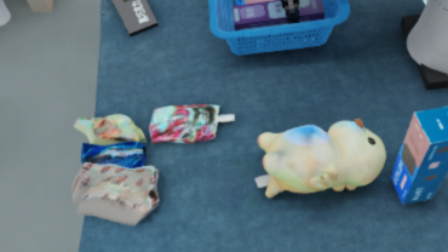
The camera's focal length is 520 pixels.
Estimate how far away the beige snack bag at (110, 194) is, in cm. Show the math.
True size ≈ 16.7 cm
Edge pixels: (72, 192), (158, 197)
Apparent size = √((158 - 72)² + (197 - 192)²) = 86 px
Depth = focal length · true size / apparent size = 520 · 16.7 / 86 = 101.0 cm
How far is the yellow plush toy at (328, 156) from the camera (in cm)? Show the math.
True size ≈ 19.8 cm
Edge pixels: (262, 165), (384, 150)
Apparent size = √((384 - 262)² + (165 - 150)²) = 123 px
Depth = focal length · true size / apparent size = 520 · 19.8 / 123 = 83.7 cm
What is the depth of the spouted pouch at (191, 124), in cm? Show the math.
True size ≈ 13.8 cm
Edge pixels: (149, 126), (217, 123)
Apparent size = √((217 - 149)² + (126 - 123)²) = 68 px
Depth = focal length · true size / apparent size = 520 · 13.8 / 68 = 105.5 cm
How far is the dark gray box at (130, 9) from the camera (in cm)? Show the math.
True size ≈ 7.6 cm
Edge pixels: (119, 15), (147, 1)
Apparent size = √((147 - 119)² + (15 - 1)²) = 31 px
Depth = focal length · true size / apparent size = 520 · 7.6 / 31 = 127.5 cm
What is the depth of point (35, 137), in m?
2.02
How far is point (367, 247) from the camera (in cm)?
82.9
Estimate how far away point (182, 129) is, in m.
1.00
